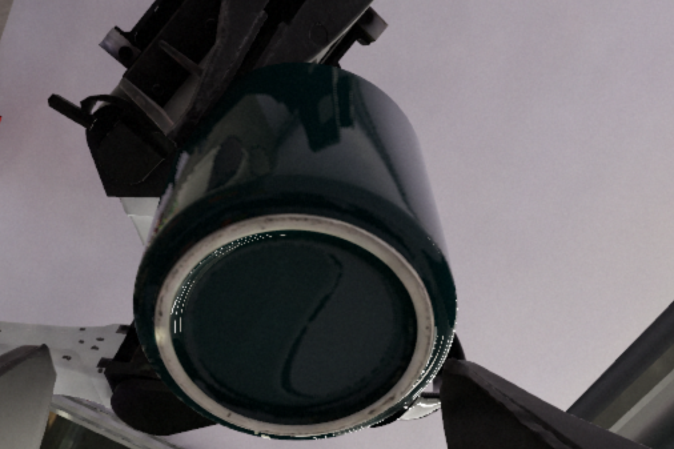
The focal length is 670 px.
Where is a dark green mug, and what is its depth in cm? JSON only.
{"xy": [284, 276], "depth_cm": 16.0}
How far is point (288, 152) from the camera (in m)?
0.16
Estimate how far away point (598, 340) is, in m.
0.96
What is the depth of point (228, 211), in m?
0.15
